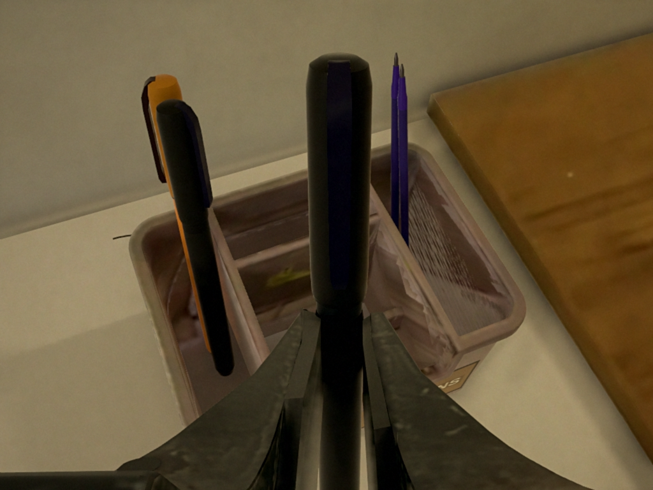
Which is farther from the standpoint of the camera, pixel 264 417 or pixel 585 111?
pixel 585 111

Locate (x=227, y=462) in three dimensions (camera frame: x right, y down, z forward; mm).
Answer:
(-11, 25, 75)

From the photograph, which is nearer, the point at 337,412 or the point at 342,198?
the point at 342,198

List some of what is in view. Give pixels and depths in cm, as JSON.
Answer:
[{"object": "ink refill", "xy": [405, 182], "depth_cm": 30.0}, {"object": "black pen", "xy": [205, 259], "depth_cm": 26.6}, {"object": "black cylinder", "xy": [344, 120], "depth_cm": 11.1}]

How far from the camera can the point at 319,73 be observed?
0.111 m

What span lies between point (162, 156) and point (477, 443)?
0.194 metres

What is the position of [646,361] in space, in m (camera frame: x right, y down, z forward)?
(0.157, 0.057, 0.325)

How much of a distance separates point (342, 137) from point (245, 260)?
15.9 centimetres

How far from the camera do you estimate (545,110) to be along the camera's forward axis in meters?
0.406

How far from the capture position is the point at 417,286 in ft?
0.872

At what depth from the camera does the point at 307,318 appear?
13.6cm

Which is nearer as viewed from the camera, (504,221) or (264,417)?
(264,417)

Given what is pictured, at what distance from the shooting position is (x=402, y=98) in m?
0.276

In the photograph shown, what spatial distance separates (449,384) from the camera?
30.5 cm

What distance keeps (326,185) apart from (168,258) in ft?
0.624

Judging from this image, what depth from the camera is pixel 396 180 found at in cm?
30.6

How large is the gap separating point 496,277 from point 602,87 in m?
0.215

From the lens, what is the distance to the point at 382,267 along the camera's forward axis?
0.977 ft
